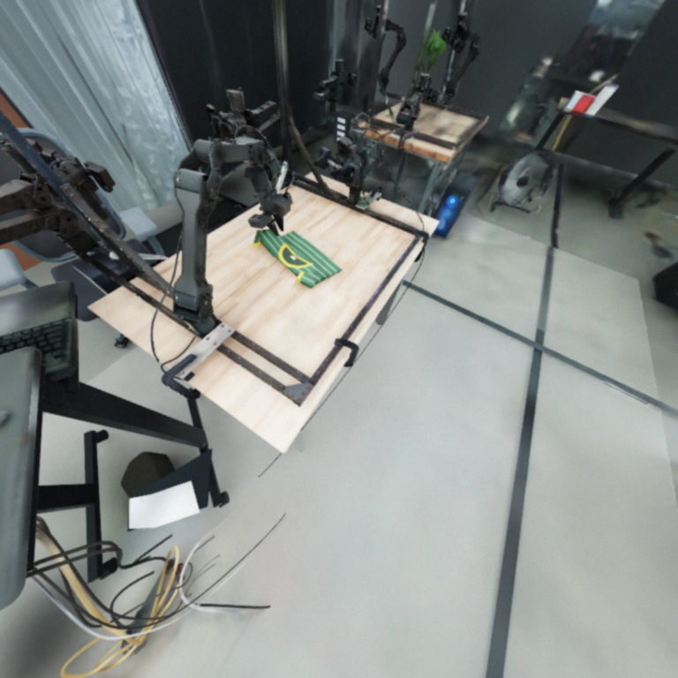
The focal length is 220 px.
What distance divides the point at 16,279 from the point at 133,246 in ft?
1.921

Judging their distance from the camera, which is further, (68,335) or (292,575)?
(292,575)

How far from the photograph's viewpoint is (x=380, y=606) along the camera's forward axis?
40.10 inches

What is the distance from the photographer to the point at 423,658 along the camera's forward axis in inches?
37.40

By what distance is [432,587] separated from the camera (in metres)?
1.063

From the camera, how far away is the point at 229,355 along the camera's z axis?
63.2cm

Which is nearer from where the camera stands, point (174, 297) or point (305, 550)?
point (174, 297)

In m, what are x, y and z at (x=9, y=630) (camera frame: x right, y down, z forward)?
(-1.328, 1.175, 0.901)

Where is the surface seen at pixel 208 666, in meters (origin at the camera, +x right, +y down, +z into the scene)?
(-0.520, 1.311, 0.894)

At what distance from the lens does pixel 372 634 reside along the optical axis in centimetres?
97.3

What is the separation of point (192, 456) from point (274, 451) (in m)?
0.451

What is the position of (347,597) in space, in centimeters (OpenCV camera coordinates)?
(3.8, 118.2, 102.5)

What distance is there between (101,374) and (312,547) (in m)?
1.663

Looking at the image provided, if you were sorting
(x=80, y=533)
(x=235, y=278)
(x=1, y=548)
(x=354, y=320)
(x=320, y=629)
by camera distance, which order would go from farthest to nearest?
(x=80, y=533) > (x=320, y=629) > (x=235, y=278) > (x=354, y=320) > (x=1, y=548)

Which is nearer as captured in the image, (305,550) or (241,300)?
(241,300)

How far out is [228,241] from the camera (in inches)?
35.87

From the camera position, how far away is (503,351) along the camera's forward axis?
1801 millimetres

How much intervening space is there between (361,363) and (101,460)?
1.591 meters

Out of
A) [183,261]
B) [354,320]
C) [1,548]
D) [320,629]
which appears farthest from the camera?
[320,629]

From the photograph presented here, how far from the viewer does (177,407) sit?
138.8 centimetres

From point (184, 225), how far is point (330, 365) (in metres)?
0.502

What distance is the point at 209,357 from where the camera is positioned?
645mm

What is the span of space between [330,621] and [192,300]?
1.440 meters
